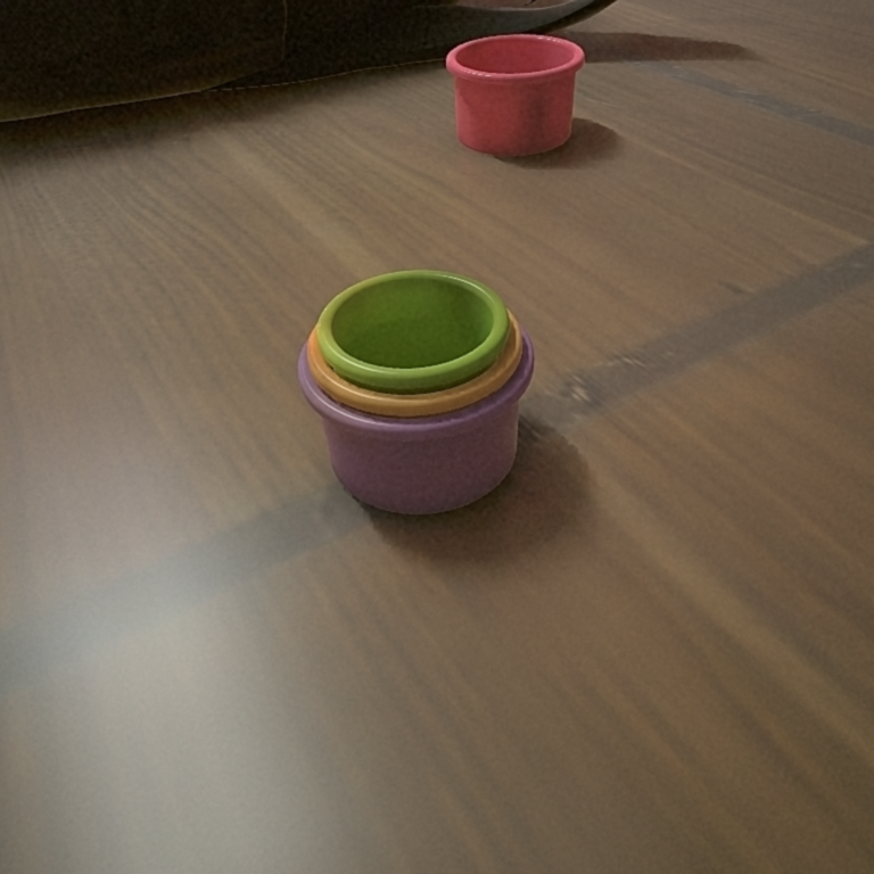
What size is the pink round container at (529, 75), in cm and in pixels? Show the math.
Physical span ≈ 5.8 cm
Opposite edges: (455, 95), (573, 95)
Apparent span = 573 − 455 = 118 px
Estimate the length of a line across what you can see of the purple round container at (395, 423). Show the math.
Physical span ≈ 5.2 cm
Opposite edges: (323, 429), (518, 414)
Apparent span = √((518 − 323)² + (429 − 414)²) = 196 px
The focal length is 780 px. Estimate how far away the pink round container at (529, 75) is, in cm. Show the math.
Depth = focal length × physical span / apparent span = 780 × 5.8 / 118 = 38.3 cm
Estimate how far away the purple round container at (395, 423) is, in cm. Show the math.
Depth = focal length × physical span / apparent span = 780 × 5.2 / 196 = 20.7 cm
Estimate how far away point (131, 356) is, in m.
0.275
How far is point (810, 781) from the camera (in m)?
0.154
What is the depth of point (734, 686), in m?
0.170
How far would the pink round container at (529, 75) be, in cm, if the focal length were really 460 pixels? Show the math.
Depth = focal length × physical span / apparent span = 460 × 5.8 / 118 = 22.6 cm
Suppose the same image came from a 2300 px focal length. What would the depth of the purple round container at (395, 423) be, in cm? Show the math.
Depth = focal length × physical span / apparent span = 2300 × 5.2 / 196 = 61.0 cm
